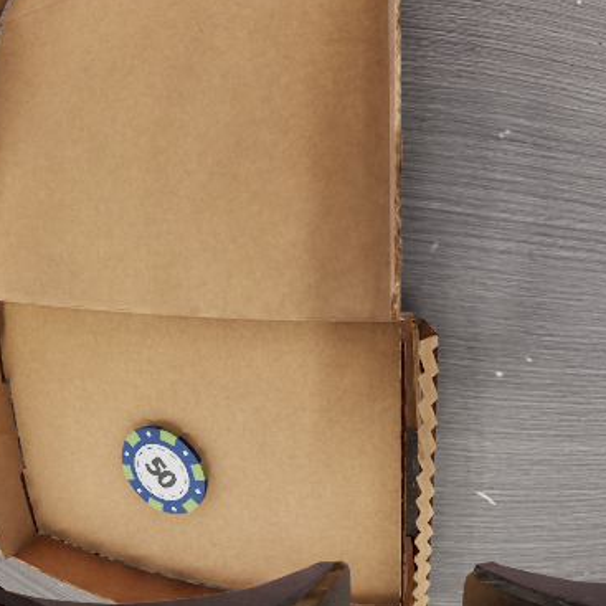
what depth is point 352,172 at
It's about 12.1 centimetres away.
From the camera, how far is point 575,573?
The camera is 14.4 centimetres from point 575,573.
What's the length of the vector from the brown cardboard box at 268,80 to point 575,573?
I get 23.0 centimetres.
